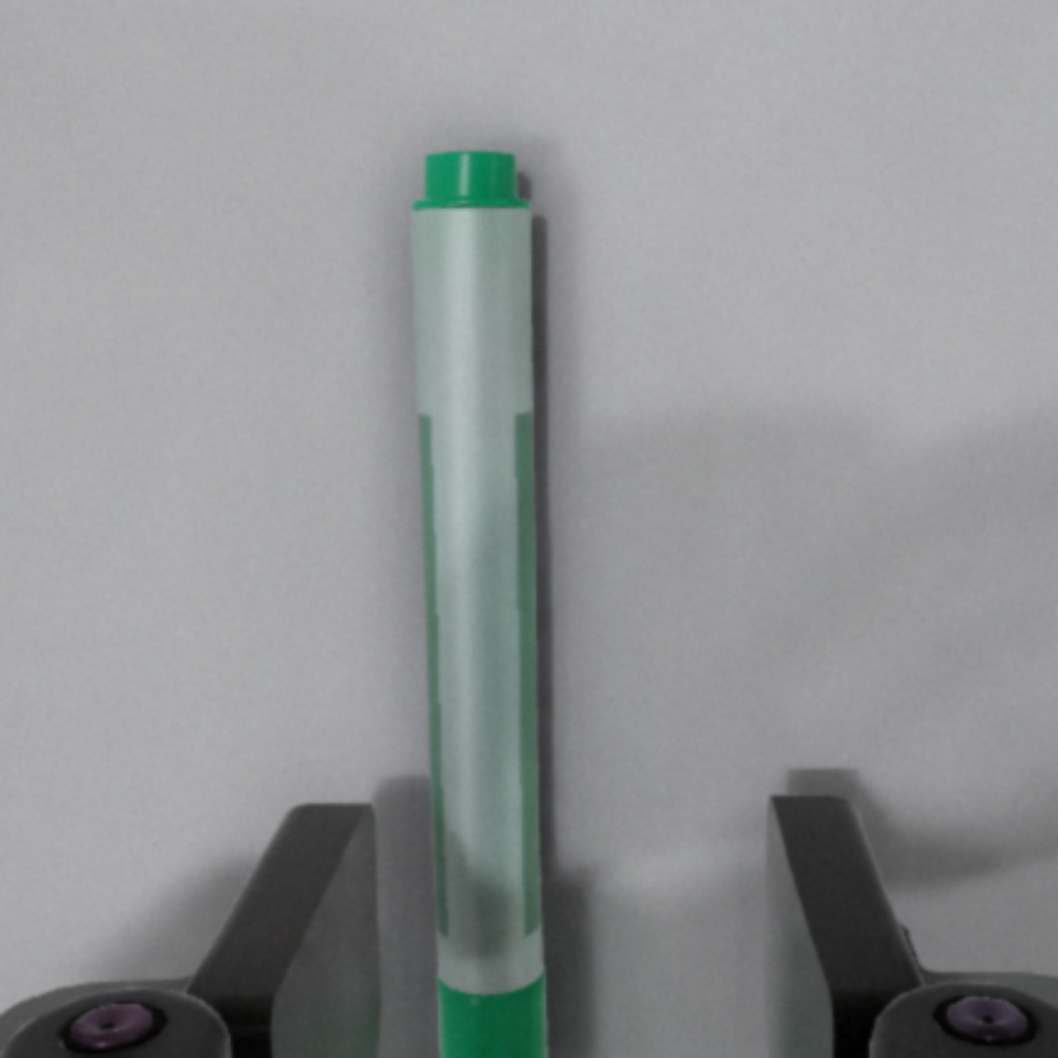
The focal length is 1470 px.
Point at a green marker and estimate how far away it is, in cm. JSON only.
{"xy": [498, 691], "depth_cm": 13.0}
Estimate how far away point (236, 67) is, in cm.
13.0
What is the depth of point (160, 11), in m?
0.129
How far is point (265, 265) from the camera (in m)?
0.133
